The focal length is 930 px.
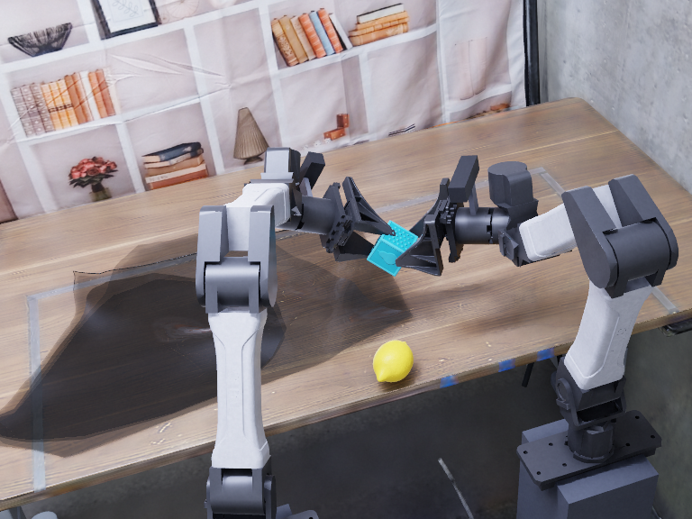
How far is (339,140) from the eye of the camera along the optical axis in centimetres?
204.6

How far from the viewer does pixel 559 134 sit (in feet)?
6.670

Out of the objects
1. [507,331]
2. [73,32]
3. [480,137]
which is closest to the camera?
[507,331]

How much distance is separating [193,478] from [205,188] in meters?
0.890

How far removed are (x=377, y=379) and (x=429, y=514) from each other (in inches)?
39.43

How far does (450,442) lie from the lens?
2.494 m

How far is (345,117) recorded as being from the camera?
2019 mm

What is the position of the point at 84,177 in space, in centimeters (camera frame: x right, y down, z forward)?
(-53.3, -16.6, 189.6)

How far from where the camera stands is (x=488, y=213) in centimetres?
139.2

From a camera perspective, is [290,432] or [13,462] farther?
[290,432]

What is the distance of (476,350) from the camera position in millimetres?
1518

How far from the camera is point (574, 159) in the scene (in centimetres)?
195.1

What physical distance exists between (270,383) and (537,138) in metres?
0.889

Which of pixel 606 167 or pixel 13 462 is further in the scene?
pixel 606 167

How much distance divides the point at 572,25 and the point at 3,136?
1.263 metres

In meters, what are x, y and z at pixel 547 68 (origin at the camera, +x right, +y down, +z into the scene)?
(0.499, -0.475, 2.306)

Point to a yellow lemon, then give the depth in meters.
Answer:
(398, 360), 1.439 meters

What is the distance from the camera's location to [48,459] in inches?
55.04
